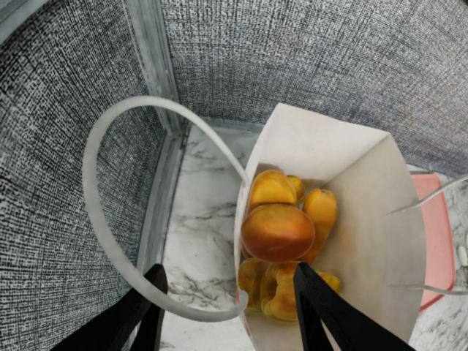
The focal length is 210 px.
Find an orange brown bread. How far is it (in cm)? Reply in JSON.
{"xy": [277, 242], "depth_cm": 22.4}
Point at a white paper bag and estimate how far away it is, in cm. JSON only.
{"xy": [386, 278], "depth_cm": 15.3}
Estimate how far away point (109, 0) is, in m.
0.162
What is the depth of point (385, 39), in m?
0.229
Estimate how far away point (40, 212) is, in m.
0.142
